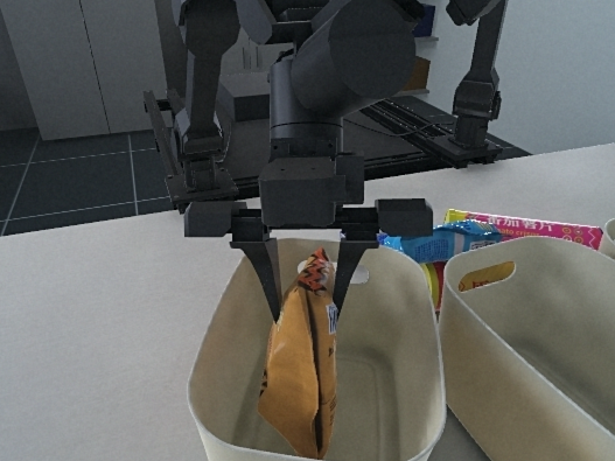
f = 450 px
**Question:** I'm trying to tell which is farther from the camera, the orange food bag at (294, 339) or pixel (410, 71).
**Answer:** The orange food bag at (294, 339).

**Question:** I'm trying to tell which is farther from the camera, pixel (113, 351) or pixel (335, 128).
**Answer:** Pixel (113, 351).

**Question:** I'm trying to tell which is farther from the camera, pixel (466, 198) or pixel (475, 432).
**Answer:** Pixel (466, 198).

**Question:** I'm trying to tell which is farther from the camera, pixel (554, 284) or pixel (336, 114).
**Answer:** Pixel (554, 284).

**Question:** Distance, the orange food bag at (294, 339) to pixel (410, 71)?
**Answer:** ~0.195 metres

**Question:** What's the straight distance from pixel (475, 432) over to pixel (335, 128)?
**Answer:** Close to 0.315 metres.

